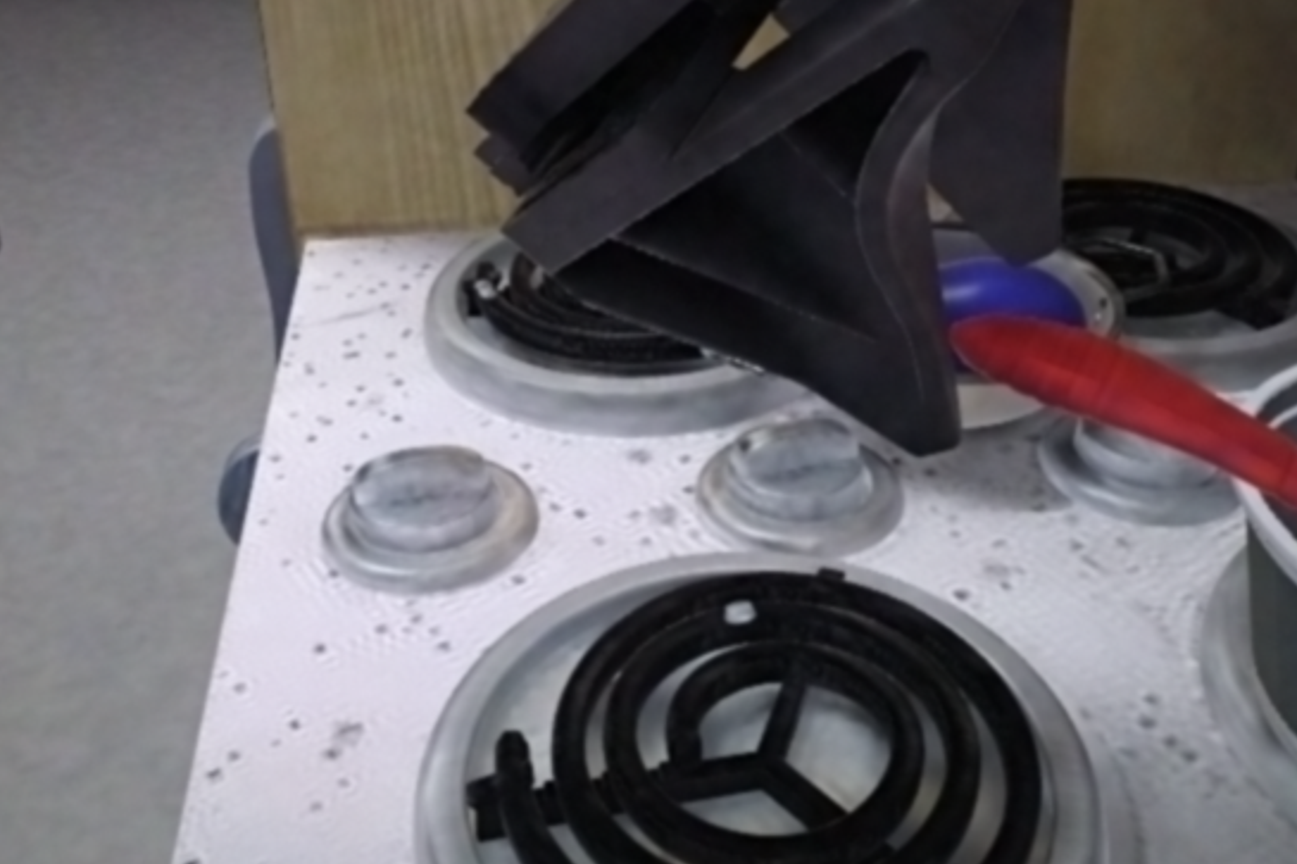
Q: The stove knob located at (420,517) — how wide is it in reality? Roughly is fine.
A: About 4 centimetres.
Q: What's the z-distance of the stove knob located at (420,517) from the camera? Roughly is fine.
A: About 35 centimetres.
